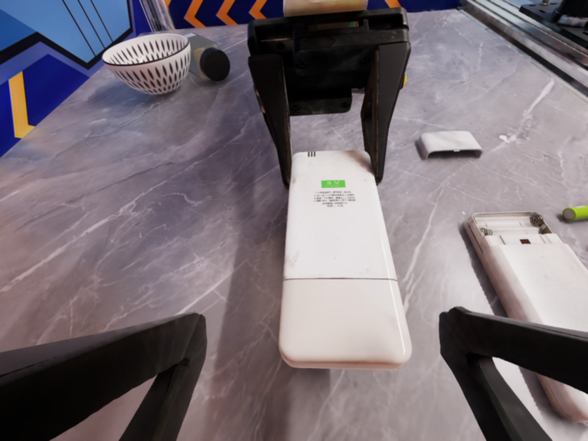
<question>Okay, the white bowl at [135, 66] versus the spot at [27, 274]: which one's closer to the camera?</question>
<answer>the spot at [27, 274]</answer>
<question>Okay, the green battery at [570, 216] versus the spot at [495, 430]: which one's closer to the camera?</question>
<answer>the spot at [495, 430]</answer>
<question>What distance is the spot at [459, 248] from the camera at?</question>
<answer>around 203mm</answer>
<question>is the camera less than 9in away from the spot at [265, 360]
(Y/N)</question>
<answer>Y</answer>
